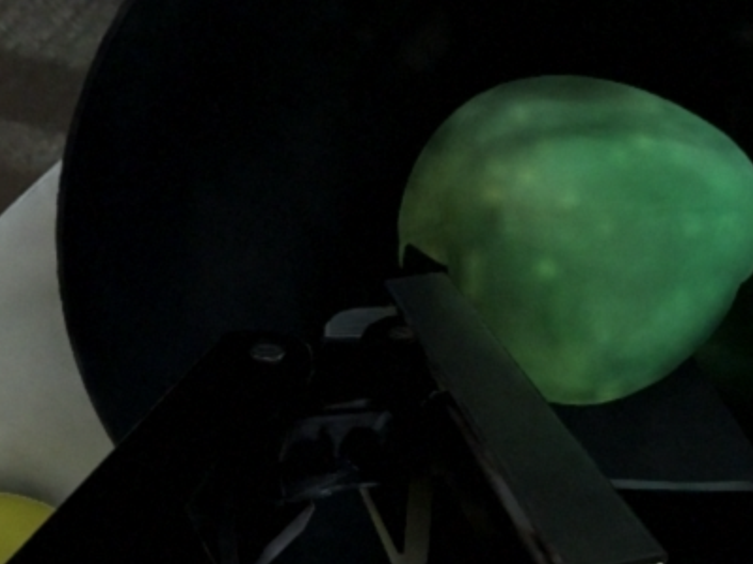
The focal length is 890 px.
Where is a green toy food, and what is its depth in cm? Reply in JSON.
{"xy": [565, 170], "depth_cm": 13.5}
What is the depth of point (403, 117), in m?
0.19
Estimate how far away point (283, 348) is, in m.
0.12
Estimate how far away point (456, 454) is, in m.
0.09
